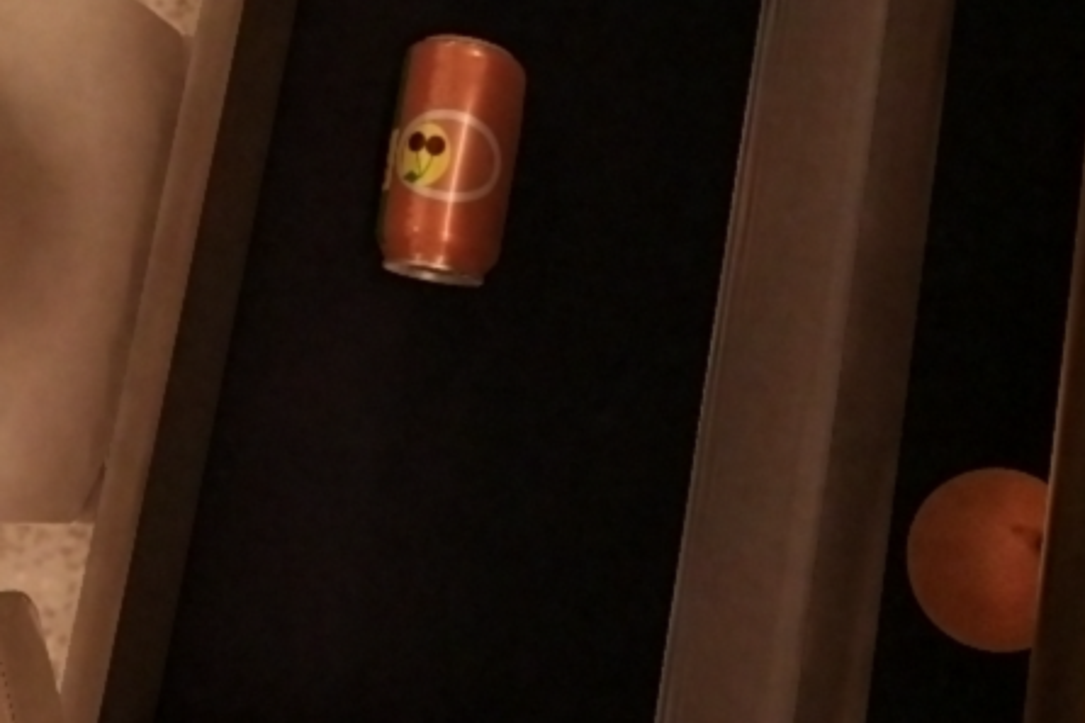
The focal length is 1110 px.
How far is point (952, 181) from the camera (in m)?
0.407
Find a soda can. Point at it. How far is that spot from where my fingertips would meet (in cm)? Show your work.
Where the fingertips would meet: pixel (629, 697), depth ≈ 10.4 cm
Soda can: pixel (443, 169), depth ≈ 56.1 cm
Forward = object depth - fingertip depth = 56.1 - 10.4 = 45.7 cm
Right of the fingertips ≈ -9.1 cm
Down from the fingertips ≈ -11.8 cm
Straight-line distance = √(forward² + right² + down²) = √(45.7² + (-9.1)² + (-11.8)²) = 48.1 cm
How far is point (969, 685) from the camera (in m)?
0.391
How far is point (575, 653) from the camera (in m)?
0.615
